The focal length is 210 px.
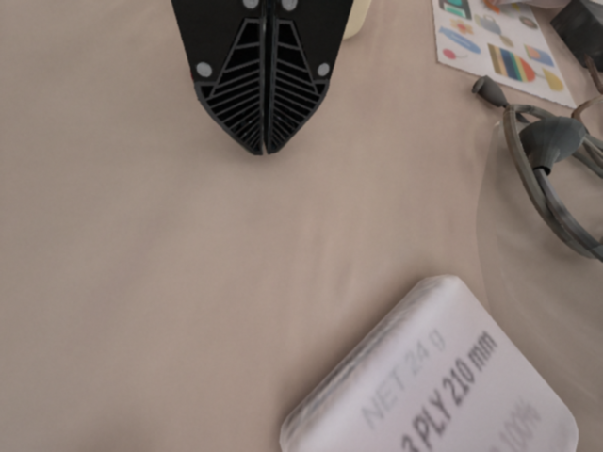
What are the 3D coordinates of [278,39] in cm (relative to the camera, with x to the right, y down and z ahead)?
(-0.7, -6.0, 6.9)

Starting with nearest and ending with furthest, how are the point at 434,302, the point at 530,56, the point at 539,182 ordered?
1. the point at 434,302
2. the point at 539,182
3. the point at 530,56

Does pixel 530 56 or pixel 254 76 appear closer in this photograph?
pixel 254 76

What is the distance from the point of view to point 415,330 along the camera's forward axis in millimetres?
86

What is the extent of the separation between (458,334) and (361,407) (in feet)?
0.16

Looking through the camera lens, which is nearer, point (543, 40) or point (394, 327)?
point (394, 327)

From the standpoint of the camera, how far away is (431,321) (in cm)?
8.9

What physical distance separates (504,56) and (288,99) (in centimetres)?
28.9

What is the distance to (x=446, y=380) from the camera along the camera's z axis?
8.1cm

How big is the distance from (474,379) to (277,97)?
13.6cm

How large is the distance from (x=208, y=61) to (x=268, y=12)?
0.077 feet

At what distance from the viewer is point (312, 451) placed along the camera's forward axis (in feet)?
0.22

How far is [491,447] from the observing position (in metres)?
0.07

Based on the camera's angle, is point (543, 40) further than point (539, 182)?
Yes

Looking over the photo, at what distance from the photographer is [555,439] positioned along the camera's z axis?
3.04 inches

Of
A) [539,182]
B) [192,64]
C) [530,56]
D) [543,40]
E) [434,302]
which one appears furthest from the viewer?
[543,40]

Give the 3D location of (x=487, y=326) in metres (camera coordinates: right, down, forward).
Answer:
(0.079, 0.043, 0.091)

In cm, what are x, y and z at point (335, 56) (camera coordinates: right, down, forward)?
(1.2, -6.2, 7.8)

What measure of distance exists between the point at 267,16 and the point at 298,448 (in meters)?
0.13

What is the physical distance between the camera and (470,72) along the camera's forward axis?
20.2 cm

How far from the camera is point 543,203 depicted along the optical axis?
12.8 cm

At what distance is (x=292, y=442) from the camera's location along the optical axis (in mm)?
68
